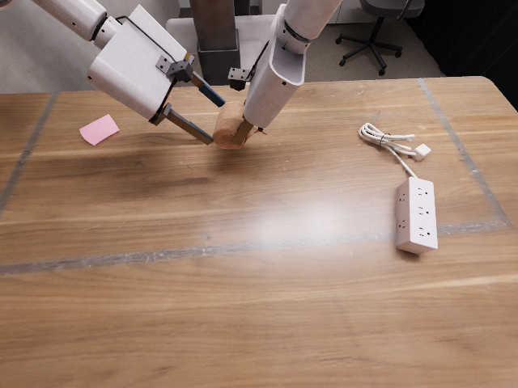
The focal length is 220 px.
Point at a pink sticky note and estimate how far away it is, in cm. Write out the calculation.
Pixel: (87, 132)
Edge pixels: (84, 138), (113, 121)
Apparent size = √((113 - 84)² + (138 - 121)²) = 34 px
True size ≈ 7.9 cm
Depth = focal length × true size / apparent size = 220 × 7.9 / 34 = 51.1 cm
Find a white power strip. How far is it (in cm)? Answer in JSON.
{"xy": [421, 227], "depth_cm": 39.2}
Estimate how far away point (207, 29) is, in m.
0.661
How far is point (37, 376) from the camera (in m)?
0.327
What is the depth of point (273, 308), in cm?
37.2
